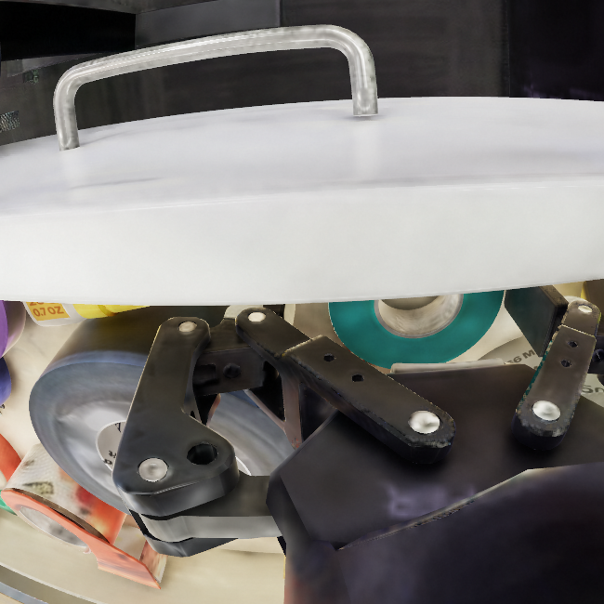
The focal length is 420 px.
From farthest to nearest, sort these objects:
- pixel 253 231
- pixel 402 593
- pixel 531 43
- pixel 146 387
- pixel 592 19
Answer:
pixel 531 43, pixel 592 19, pixel 146 387, pixel 253 231, pixel 402 593

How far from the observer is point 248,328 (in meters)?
0.110

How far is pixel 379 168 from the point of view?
62 millimetres

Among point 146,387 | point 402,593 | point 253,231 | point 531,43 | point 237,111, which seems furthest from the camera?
point 531,43

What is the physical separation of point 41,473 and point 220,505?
0.264 meters

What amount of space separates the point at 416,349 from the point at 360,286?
11.8cm

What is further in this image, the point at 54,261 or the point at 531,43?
the point at 531,43

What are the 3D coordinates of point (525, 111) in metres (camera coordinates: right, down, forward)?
(0.075, -0.061, 0.116)

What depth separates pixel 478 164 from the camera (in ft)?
0.201

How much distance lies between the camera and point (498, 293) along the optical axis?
0.514 ft

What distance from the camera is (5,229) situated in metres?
0.064

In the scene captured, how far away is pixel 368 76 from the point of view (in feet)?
0.334

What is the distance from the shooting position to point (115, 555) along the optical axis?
260mm

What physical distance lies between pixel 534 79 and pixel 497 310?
2.047 ft

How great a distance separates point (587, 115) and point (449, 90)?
2.503ft

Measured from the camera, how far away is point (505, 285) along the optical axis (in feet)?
0.205

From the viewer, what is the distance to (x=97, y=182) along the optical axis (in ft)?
0.238

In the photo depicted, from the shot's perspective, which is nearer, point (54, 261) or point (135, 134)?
point (54, 261)

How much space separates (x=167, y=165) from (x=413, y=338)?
0.410 feet

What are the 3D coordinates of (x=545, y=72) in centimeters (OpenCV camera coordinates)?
(38.9, -35.0, 51.4)

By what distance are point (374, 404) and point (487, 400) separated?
0.092 ft

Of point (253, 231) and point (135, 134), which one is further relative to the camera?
point (135, 134)

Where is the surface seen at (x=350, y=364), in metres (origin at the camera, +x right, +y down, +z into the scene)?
(0.010, 0.014, 0.091)
